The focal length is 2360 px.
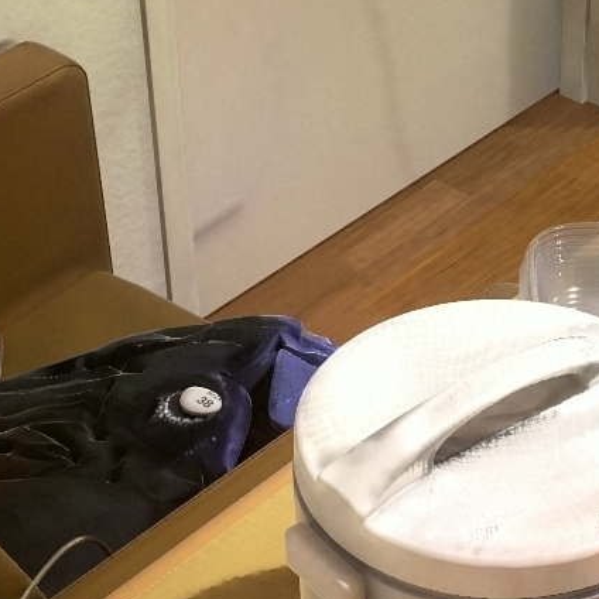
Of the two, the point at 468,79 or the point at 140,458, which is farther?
the point at 468,79

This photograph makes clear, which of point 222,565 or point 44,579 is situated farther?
point 44,579

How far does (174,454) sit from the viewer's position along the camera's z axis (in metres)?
2.115

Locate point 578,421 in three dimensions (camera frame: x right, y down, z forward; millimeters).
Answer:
(176, 77, 1490)

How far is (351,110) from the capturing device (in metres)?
3.272

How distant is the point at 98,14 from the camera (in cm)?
260.1

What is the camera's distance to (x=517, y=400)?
1.513 meters

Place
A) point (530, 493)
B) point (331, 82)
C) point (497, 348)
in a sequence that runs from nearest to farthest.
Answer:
point (530, 493) → point (497, 348) → point (331, 82)

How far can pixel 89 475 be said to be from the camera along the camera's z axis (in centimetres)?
207.3

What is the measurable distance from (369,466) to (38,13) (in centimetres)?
121.6

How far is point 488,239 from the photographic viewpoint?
3359 millimetres

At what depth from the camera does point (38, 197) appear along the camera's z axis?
99.25 inches

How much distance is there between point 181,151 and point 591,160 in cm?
91.9

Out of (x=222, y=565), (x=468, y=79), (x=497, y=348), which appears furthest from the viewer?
(x=468, y=79)

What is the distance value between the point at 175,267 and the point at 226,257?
339 mm

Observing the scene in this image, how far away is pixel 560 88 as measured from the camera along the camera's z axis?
3.641m

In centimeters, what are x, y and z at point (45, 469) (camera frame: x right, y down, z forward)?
(-22.3, 15.0, 207.8)

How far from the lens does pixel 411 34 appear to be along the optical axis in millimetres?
3303

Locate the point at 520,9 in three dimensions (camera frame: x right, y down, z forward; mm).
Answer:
(325, -427, 3476)

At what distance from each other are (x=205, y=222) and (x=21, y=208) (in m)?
0.651

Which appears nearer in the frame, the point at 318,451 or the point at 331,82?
the point at 318,451

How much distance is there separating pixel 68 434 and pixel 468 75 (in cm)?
147.1

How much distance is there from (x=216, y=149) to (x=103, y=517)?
1.117 metres
